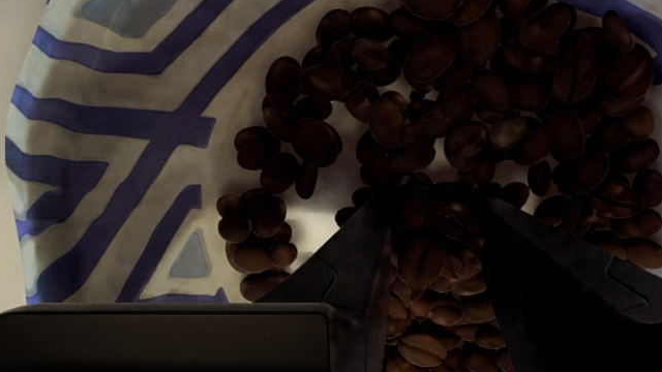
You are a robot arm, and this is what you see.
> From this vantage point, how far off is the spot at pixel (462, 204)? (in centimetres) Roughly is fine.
About 11 centimeters
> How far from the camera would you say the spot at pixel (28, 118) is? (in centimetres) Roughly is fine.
About 8 centimeters
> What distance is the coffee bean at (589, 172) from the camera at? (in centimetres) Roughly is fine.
About 10 centimeters
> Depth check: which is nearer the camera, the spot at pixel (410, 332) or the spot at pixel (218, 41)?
The spot at pixel (218, 41)
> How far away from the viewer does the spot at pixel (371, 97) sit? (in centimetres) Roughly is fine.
About 11 centimeters
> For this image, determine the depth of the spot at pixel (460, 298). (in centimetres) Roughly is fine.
About 12 centimeters
